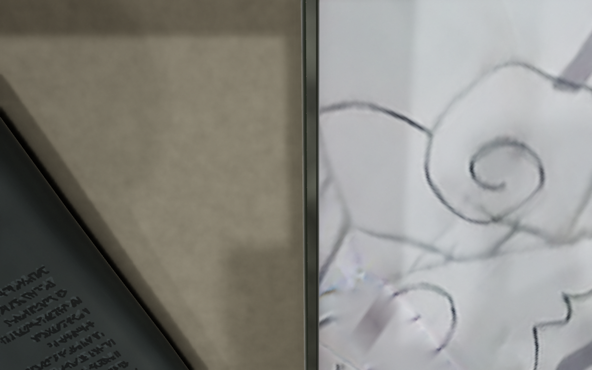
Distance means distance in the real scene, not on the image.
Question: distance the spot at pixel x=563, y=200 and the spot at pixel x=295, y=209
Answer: 74 millimetres

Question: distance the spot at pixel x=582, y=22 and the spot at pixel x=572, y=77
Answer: 13 millimetres

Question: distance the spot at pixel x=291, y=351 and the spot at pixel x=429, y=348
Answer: 42 millimetres

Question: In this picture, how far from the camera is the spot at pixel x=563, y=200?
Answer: 121 millimetres

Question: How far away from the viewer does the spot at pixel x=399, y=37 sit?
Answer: 110 millimetres

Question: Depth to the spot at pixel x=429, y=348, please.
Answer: 134 millimetres

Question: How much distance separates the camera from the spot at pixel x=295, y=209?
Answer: 119 millimetres

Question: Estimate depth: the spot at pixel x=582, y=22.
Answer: 109 millimetres

